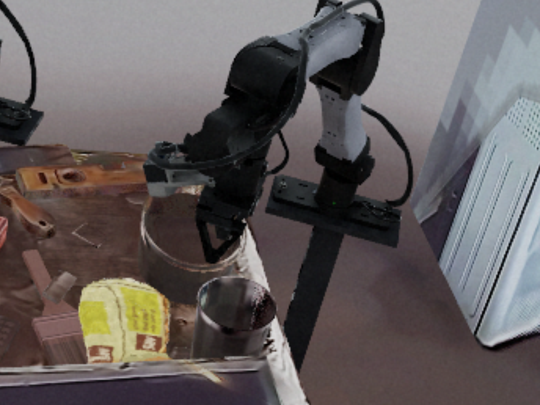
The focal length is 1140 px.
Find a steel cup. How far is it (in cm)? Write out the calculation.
Pixel: (236, 305)
Edges: (196, 315), (271, 324)
Size in pixels = √((271 − 196)² + (324 − 315)²) = 76 px
Physical size ≈ 9.6 cm
Distance = focal length × physical size ÷ size in pixels = 1140 × 9.6 ÷ 76 = 144.0 cm
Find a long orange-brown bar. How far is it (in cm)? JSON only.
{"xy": [43, 184], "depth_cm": 172.2}
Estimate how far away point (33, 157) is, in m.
1.789
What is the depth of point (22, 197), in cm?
168.9
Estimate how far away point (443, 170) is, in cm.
302.1
